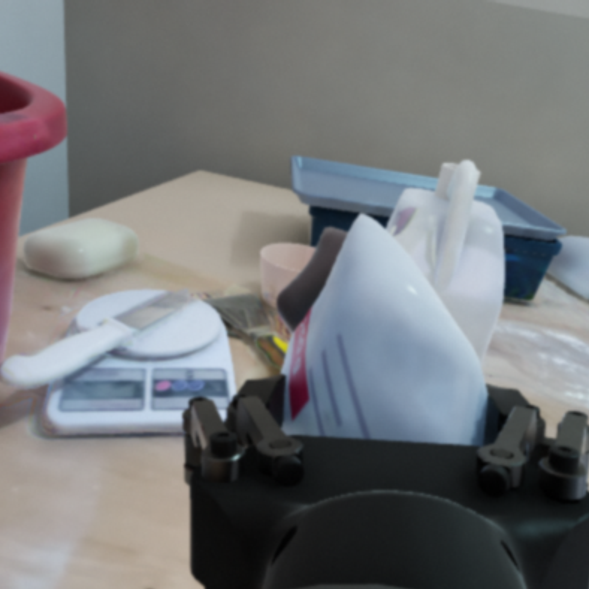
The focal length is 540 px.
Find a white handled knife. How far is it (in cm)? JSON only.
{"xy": [53, 356], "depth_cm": 44.5}
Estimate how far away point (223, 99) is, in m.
1.329
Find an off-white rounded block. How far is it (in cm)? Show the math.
Location: (72, 239)
Edge pixels: (25, 264), (135, 234)
Apparent span = sqrt((135 - 25)^2 + (264 - 234)^2) = 114 px
True span ≈ 14.6 cm
Distance from the camera = focal length * true span / apparent span = 540 * 14.6 / 114 = 69.2 cm
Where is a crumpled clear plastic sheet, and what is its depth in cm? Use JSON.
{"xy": [571, 378], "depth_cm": 65.8}
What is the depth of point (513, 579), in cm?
8.6
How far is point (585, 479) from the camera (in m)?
0.118
